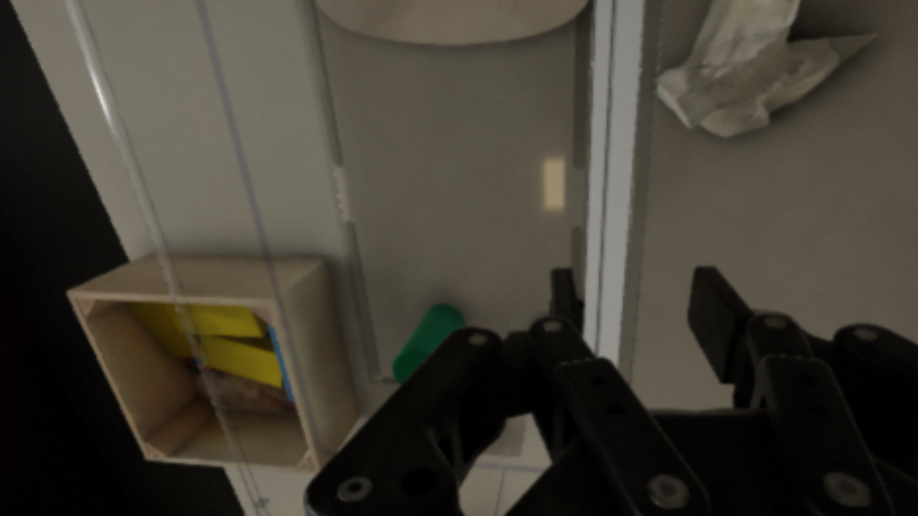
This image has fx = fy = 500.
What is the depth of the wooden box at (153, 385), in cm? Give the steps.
Physical size ~ 13.8 cm
Opposite edges: (110, 271), (183, 462)
Apparent size = sqrt((183 - 110)**2 + (462 - 271)**2) = 204 px
Depth = focal length * physical size / apparent size = 500 * 13.8 / 204 = 33.8 cm
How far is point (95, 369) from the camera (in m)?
0.772
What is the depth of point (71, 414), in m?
0.815
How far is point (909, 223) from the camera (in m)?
0.275
